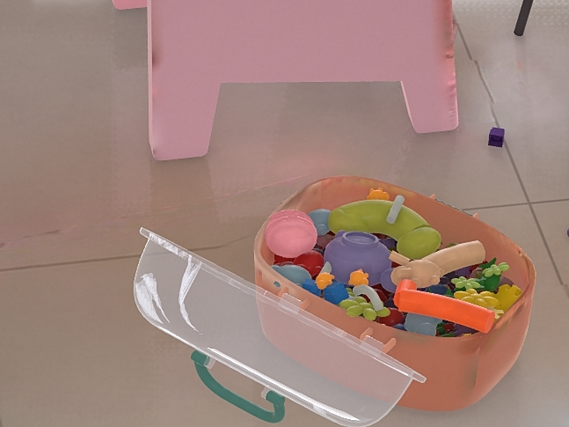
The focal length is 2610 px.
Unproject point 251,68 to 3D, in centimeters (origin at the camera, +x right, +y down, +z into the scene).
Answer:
(-4.7, -20.8, 375.5)

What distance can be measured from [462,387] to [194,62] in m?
0.666

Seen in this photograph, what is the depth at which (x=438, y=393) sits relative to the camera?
338.2 centimetres

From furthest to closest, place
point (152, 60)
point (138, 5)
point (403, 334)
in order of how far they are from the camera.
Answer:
point (138, 5), point (152, 60), point (403, 334)

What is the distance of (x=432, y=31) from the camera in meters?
3.778

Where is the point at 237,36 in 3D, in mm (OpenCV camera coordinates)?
(-66, -251, 3715)

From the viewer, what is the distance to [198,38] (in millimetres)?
3703

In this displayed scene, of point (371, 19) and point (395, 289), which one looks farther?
point (371, 19)

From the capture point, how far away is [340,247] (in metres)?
3.440

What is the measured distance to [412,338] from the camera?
10.912ft

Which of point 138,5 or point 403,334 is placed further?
point 138,5

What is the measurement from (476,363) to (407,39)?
613mm

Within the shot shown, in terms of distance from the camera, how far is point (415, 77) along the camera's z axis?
3824 millimetres

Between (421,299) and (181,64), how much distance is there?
604 millimetres

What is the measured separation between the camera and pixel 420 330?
131.81 inches

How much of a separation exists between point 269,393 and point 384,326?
0.762ft

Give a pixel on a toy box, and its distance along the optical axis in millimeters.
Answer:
[322,357], 3067 millimeters

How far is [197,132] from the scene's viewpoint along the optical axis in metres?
3.808
